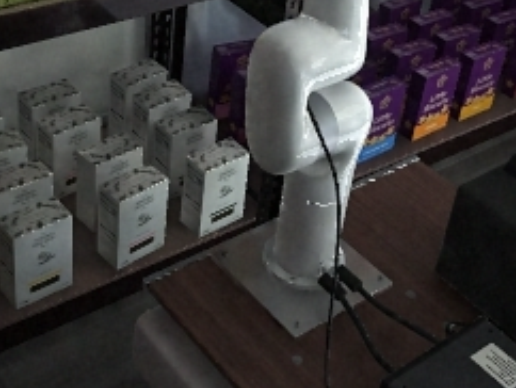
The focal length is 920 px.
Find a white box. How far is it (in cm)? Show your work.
Location: (133, 233)
Edge pixels: (133, 168), (133, 261)
Size in the image = 261 - 168 = 93 px
Actual size ≈ 19.2 cm
Depth = focal length · actual size / size in the image = 920 · 19.2 / 93 = 189.9 cm
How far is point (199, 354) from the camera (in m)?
1.336
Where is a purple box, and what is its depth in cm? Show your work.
Location: (433, 79)
Edge pixels: (419, 138), (438, 59)
Size in the image = √((438 - 419)² + (138 - 59)²) = 81 px
Actual size ≈ 20.9 cm
Depth = focal length · actual size / size in the image = 920 · 20.9 / 81 = 237.4 cm
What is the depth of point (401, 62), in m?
2.310
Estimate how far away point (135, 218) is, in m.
1.795
